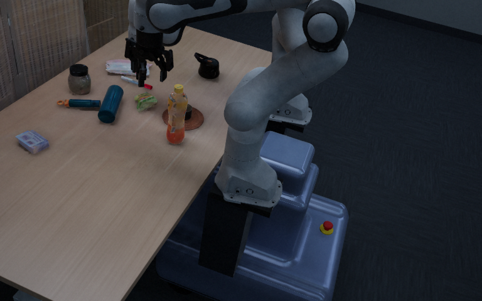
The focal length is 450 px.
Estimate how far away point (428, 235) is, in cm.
244.6
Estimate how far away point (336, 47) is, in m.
1.05
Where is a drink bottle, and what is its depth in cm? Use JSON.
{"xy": [172, 130], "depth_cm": 158.0}
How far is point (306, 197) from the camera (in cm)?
166.2
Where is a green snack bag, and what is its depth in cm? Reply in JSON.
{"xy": [143, 101], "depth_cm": 174.9}
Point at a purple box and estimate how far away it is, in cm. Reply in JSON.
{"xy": [37, 145], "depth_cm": 147.6}
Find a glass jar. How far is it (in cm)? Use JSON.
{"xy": [80, 82], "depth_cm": 173.3}
